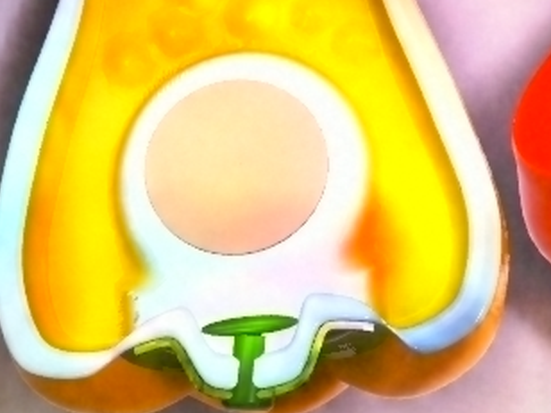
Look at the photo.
What's the distance to the spot at pixel x=432, y=92 from the camera position? 124 mm.
How far is the spot at pixel x=313, y=172 from where the picture was taken? 123 mm.
Between the spot at pixel x=439, y=93 and the spot at pixel x=306, y=233, how far is it? 19 mm.
Range to the spot at pixel x=147, y=351? 120 mm.
The spot at pixel x=478, y=270 is how far from the camera? 118 mm.
